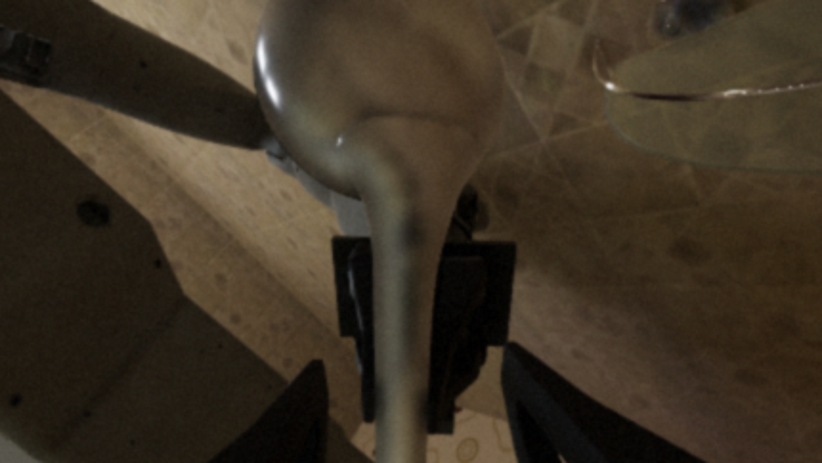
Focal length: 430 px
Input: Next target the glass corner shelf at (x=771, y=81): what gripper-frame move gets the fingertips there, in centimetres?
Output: 24.9 centimetres to the right; 4.2 centimetres up; 21.3 centimetres forward.
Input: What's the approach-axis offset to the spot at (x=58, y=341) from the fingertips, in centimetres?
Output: About 17.9 centimetres.
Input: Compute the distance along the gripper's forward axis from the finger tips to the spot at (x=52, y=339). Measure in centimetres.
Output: About 17.6 centimetres.
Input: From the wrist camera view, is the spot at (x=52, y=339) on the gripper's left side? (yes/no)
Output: Yes.
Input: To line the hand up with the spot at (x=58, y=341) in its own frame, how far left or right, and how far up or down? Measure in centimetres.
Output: 26.0 centimetres to the left; 13.6 centimetres down.
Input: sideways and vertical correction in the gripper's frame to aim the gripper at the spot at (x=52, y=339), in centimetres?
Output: 26.0 centimetres to the left; 13.1 centimetres down.
